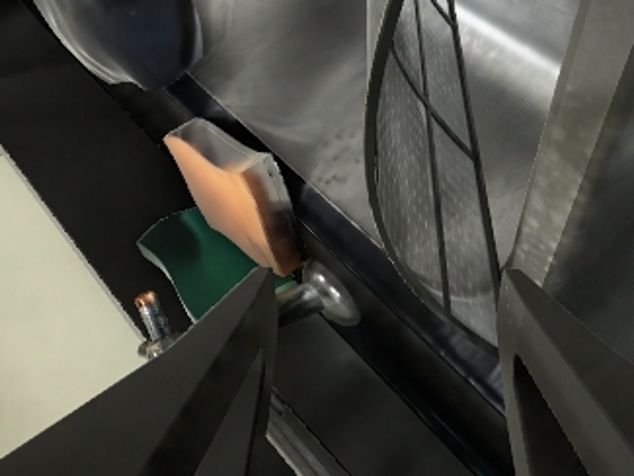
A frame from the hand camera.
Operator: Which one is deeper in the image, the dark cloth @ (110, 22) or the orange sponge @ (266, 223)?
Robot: dark cloth
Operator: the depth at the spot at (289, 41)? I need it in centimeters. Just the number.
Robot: 46.2
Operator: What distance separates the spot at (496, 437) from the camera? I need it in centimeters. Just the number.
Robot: 33.5
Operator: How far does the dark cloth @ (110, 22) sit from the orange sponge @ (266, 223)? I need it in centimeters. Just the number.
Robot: 19.3
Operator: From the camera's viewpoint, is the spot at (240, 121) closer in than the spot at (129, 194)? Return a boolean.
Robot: true
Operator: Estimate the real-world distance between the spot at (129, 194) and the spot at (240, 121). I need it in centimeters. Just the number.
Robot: 15.3
